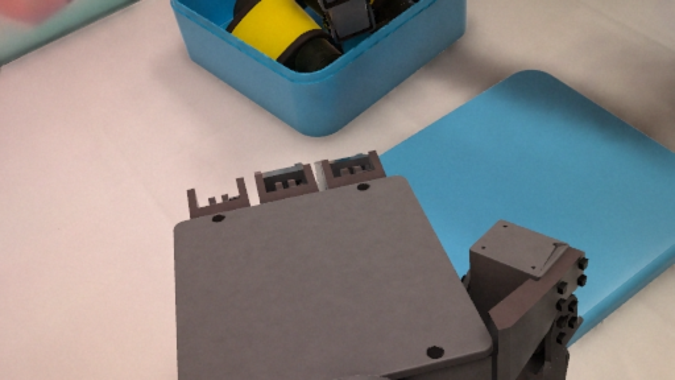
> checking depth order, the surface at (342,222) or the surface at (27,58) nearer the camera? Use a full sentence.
Between the surface at (342,222) and the surface at (27,58), the one that comes first in depth is the surface at (342,222).
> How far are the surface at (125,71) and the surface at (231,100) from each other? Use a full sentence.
Measured point to point, the surface at (125,71) and the surface at (231,100) are 0.112 meters apart.
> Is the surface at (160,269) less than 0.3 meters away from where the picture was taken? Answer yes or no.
No.
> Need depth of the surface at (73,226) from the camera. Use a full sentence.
The depth of the surface at (73,226) is 0.539 meters.
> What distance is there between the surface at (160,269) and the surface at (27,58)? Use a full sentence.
In the real scene, the surface at (160,269) and the surface at (27,58) are separated by 0.302 meters, point to point.
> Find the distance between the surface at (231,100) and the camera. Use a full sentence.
The distance between the lens and the surface at (231,100) is 0.610 meters.
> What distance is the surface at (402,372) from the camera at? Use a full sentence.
The distance from the camera to the surface at (402,372) is 0.217 meters.
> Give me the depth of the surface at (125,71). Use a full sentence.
The camera sees the surface at (125,71) at a depth of 0.653 meters.
